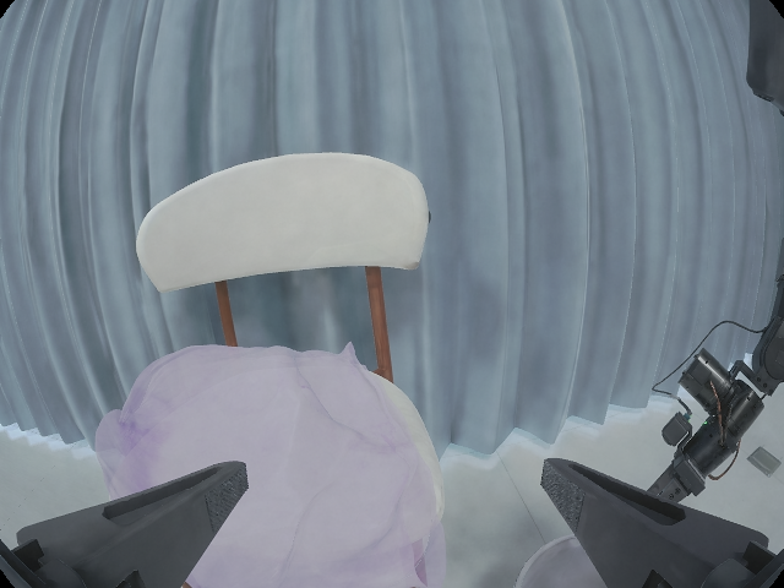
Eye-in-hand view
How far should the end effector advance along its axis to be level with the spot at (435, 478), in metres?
0.224
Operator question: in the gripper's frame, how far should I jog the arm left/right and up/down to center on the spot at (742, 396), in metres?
right 0.398 / down 0.052
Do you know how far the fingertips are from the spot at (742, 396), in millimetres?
421
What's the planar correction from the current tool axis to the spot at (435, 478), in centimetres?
right 4.3 / down 12.1
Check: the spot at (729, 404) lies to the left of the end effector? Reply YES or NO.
NO.
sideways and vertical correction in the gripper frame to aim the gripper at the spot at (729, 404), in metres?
right 0.385 / down 0.062
